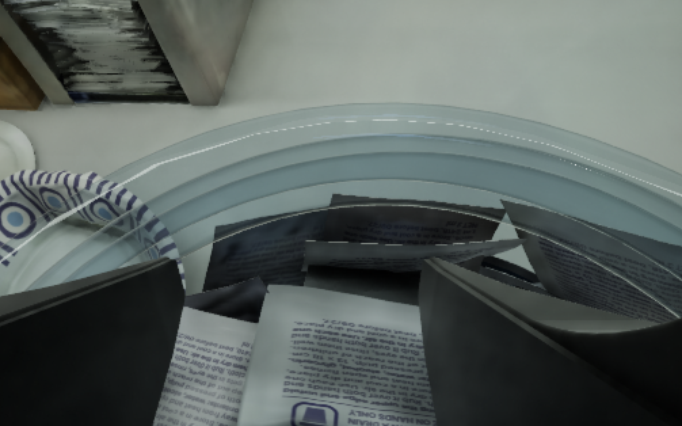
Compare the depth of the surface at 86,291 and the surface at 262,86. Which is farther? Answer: The surface at 262,86.
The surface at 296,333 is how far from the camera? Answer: ~15.3 cm.
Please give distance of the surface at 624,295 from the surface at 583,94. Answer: ~29.6 cm.
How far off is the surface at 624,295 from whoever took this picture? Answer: ~15.8 cm.
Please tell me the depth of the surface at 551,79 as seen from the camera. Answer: ~43.4 cm.
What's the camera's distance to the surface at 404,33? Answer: ~48.0 cm.
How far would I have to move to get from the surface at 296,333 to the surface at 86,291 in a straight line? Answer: ~7.5 cm.
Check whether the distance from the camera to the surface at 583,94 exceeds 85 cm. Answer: No.
